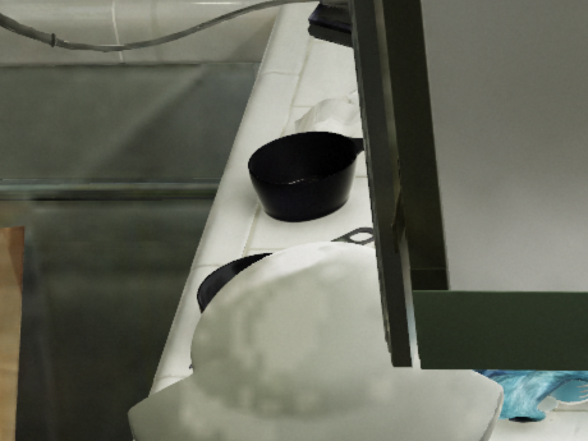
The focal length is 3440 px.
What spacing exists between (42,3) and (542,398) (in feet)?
2.82

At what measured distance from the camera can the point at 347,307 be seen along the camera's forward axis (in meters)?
2.03

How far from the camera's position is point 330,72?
300.6cm

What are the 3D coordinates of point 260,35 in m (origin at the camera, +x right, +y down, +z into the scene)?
(-0.031, -0.169, 3.141)

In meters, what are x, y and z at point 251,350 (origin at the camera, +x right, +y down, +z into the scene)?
(-0.025, 0.077, 2.021)

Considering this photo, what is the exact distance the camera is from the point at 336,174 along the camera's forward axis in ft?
9.11

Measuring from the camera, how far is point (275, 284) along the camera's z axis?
2.06m

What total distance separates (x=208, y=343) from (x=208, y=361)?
0.047 ft

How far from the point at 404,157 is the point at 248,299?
37.9 cm

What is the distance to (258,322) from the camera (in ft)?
6.68

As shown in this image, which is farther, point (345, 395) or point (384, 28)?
point (345, 395)

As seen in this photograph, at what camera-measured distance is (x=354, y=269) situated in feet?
6.73

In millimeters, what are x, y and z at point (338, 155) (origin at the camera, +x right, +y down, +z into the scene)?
(36, -54, 2835)

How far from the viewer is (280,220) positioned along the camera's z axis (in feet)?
9.18

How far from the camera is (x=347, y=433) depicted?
6.449ft

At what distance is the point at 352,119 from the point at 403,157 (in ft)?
3.90

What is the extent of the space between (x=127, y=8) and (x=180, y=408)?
1.19 metres

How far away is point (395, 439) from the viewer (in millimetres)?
1959

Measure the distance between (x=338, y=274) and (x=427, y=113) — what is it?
1.269 feet
